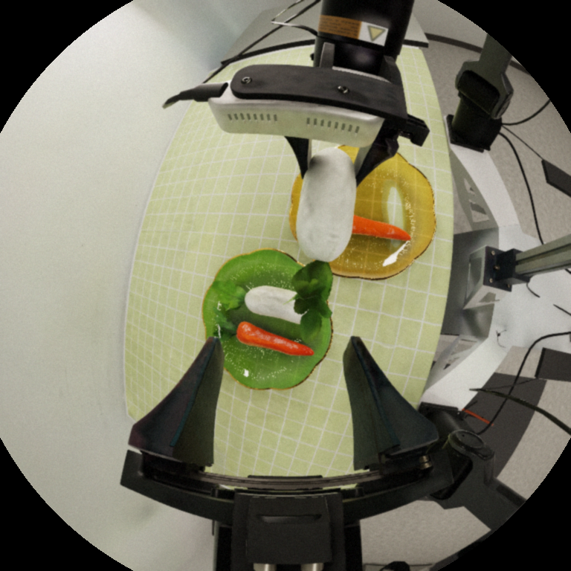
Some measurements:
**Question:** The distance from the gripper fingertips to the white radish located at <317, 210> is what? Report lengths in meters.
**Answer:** 0.115

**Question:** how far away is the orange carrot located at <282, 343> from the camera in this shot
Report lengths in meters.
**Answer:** 0.366

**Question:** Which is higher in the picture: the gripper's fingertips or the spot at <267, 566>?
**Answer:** The gripper's fingertips.

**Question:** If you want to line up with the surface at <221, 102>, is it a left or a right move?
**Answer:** left

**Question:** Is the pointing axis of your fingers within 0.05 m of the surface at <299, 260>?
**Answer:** No.

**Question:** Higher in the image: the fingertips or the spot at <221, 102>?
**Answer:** The spot at <221, 102>.

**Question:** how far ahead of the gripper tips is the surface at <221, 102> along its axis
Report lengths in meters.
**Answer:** 0.039

